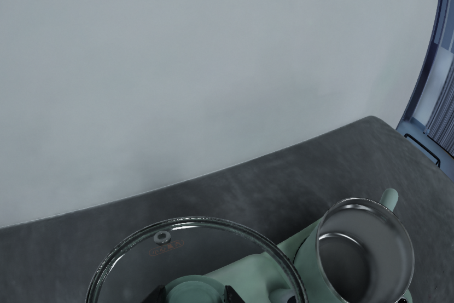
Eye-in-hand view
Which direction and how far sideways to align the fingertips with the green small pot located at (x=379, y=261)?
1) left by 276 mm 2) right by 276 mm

2

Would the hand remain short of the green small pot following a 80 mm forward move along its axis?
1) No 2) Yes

2

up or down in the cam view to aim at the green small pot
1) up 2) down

2

